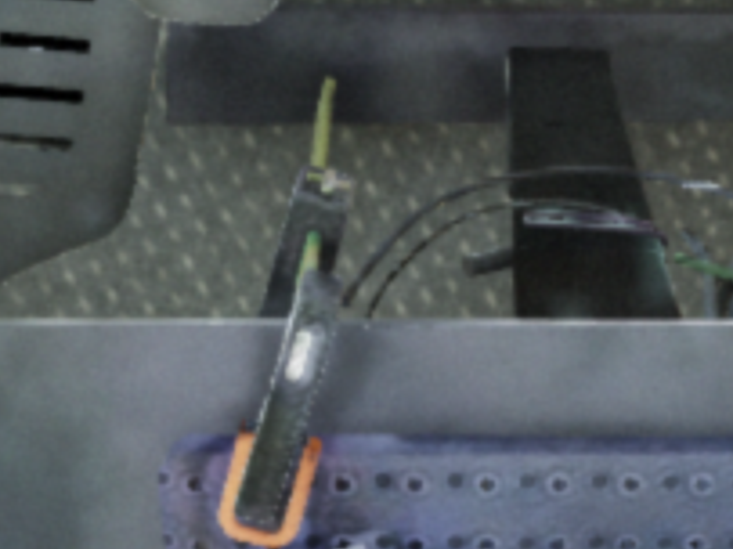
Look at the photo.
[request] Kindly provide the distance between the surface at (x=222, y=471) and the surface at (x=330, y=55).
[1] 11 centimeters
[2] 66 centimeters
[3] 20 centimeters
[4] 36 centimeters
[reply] 2
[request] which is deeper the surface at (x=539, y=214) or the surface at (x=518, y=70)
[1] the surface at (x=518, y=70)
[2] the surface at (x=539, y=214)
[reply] 1
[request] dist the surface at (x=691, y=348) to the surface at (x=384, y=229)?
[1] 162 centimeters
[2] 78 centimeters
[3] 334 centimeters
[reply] 2
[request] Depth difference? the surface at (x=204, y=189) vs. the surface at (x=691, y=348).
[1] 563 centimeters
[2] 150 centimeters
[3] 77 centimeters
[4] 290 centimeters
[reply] 3
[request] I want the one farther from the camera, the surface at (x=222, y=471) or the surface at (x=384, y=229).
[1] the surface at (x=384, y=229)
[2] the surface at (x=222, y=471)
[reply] 1
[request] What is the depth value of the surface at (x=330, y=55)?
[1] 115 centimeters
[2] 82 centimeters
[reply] 1
